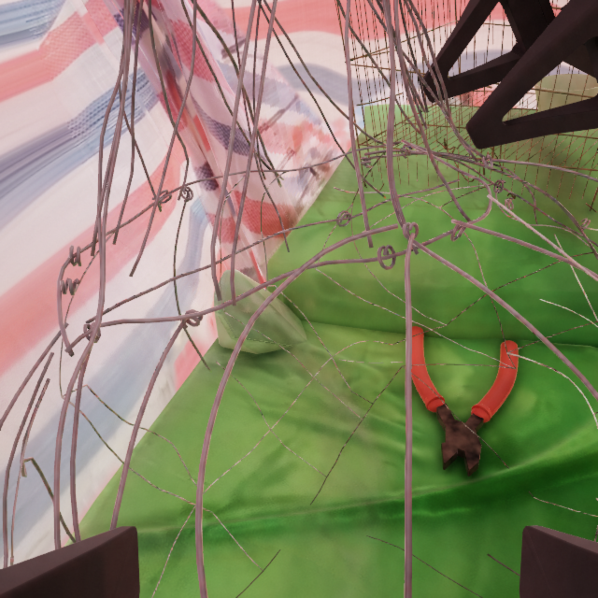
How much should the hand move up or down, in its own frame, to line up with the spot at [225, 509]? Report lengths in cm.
down 16.4
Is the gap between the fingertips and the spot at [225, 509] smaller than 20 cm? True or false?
False
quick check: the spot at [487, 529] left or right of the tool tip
right
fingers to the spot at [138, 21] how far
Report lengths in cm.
14.8
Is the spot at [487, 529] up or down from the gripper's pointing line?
down
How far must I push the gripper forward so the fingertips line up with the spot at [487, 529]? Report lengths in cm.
27.8
